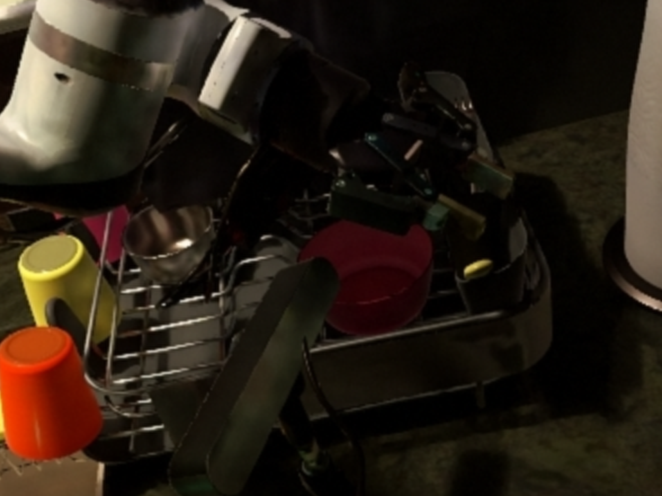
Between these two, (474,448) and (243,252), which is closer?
(474,448)

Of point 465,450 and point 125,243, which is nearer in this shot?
point 465,450

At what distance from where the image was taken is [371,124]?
62.9cm

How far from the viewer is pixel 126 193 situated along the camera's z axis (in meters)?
0.619

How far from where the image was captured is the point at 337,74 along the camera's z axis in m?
0.621

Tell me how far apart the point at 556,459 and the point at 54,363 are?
1.284 ft

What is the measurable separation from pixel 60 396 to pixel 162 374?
0.355 ft

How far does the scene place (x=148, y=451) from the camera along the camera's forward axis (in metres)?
0.715

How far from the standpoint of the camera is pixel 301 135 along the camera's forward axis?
0.616 meters

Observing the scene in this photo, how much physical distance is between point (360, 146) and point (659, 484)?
0.334 m

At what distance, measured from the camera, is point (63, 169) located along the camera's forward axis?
581 millimetres

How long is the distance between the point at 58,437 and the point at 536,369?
0.398m

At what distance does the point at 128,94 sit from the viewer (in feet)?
1.883

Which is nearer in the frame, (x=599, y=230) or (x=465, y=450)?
(x=465, y=450)

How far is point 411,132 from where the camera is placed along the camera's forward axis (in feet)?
2.048

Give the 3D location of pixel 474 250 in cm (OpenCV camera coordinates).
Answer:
(12.1, 0.2, 72.3)

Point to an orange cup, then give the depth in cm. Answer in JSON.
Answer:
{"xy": [33, 401], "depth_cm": 64.5}

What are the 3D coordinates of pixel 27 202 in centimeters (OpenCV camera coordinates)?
(-20.1, -3.0, 58.0)
